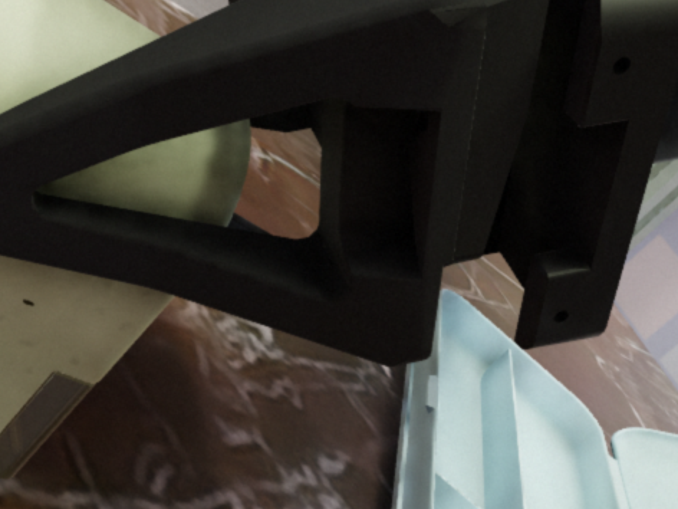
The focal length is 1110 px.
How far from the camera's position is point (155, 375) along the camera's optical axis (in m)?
0.276

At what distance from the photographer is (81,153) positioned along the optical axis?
157 mm

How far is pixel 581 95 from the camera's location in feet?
0.505

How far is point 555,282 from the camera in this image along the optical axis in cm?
17.4

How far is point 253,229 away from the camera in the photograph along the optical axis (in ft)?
0.705

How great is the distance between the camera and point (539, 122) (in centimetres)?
18.4

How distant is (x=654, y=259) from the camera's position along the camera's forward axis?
2.609 feet

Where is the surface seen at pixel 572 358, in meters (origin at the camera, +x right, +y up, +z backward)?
(0.119, -0.054, -0.573)

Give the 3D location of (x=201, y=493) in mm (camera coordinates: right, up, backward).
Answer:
(-32, -55, -252)

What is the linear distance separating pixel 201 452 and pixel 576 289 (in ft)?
0.396

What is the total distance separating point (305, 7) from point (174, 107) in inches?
0.87

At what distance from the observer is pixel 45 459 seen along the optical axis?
22.2 centimetres

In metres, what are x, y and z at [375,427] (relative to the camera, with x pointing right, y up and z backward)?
(0.011, -0.054, -0.345)

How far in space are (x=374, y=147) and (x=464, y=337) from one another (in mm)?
283

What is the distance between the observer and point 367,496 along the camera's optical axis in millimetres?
308
